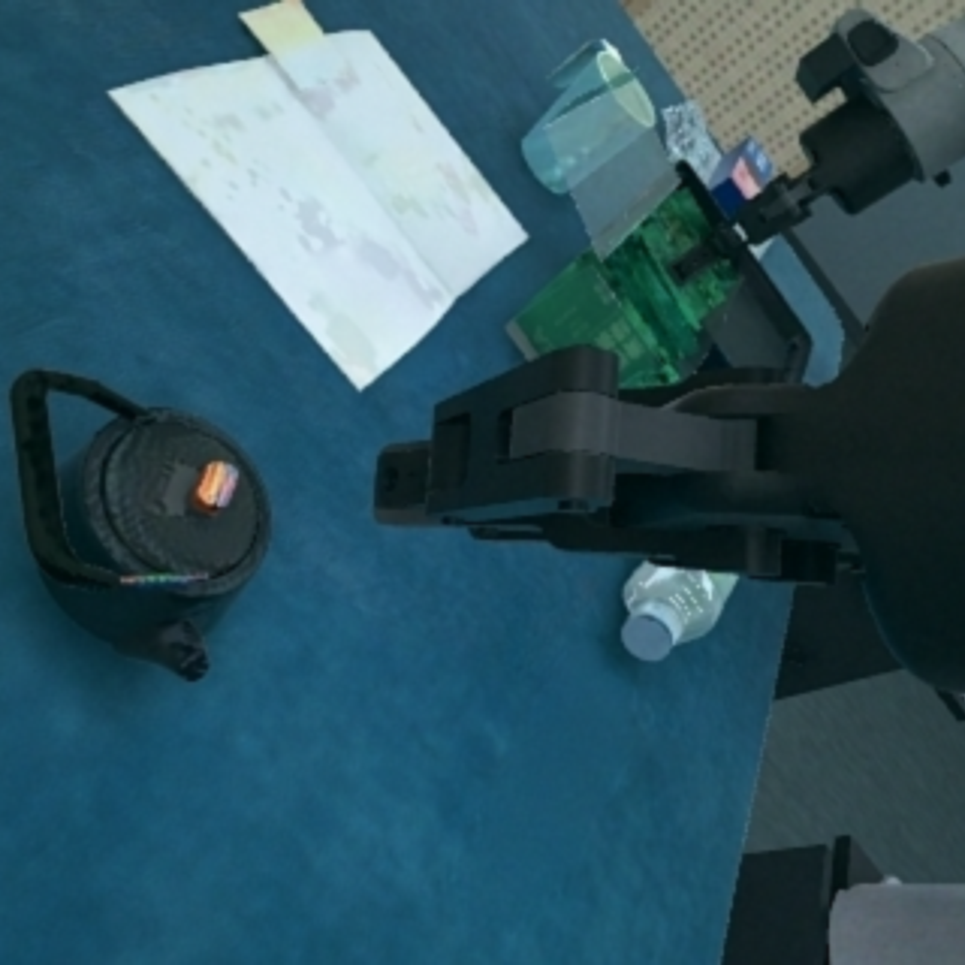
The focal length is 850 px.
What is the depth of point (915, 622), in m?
0.127
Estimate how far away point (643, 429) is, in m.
0.137
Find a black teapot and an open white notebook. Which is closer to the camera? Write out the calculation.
Black teapot: pixel (185, 601), depth ~ 31.3 cm
Open white notebook: pixel (369, 230), depth ~ 57.0 cm
Depths: 31.3 < 57.0
Closer to the camera: black teapot
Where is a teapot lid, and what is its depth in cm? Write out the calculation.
Location: (158, 511)
Edge pixels: (121, 440), (237, 557)
Apparent size = sqrt((237 - 121)**2 + (557 - 440)**2) = 165 px
Real size ~ 6.2 cm
Depth = focal length * real size / apparent size = 850 * 6.2 / 165 = 31.9 cm
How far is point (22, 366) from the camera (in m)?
0.367
